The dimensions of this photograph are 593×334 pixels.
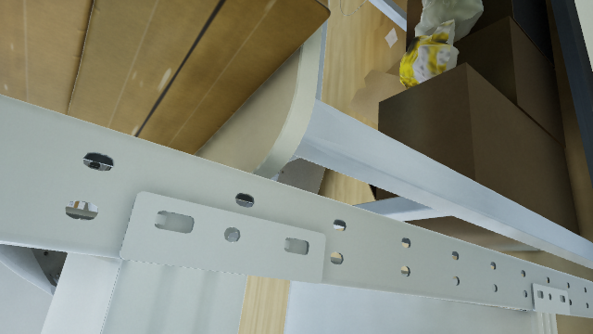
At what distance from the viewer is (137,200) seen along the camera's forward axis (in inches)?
4.78

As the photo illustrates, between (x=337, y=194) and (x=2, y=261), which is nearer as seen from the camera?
(x=2, y=261)

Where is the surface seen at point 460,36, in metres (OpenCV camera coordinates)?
(0.337, -0.268, 0.674)

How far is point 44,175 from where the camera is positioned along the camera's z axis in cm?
10.8

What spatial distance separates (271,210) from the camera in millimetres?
157

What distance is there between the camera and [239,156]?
21.2cm

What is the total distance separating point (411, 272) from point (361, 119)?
3.562 feet

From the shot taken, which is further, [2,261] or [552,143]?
[2,261]

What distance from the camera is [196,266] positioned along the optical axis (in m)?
0.130

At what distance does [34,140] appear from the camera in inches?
4.26

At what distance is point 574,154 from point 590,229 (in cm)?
15.7

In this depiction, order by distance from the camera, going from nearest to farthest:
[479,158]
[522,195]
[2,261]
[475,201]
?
[475,201]
[479,158]
[522,195]
[2,261]

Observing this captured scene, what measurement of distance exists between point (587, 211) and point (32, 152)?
846 mm

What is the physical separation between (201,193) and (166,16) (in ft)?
0.312

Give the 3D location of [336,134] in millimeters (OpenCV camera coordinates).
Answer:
(26, -20, 208)

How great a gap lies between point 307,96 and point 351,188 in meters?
1.034

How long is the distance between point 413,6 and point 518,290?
80.7 centimetres

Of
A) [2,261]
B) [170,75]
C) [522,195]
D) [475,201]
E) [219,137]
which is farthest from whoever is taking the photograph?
[2,261]

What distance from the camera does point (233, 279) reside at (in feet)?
0.452

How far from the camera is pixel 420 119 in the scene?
0.521 m

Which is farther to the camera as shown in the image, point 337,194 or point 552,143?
point 337,194

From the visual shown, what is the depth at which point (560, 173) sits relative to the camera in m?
0.644

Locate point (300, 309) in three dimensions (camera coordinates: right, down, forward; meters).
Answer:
(0.007, 0.248, 0.571)
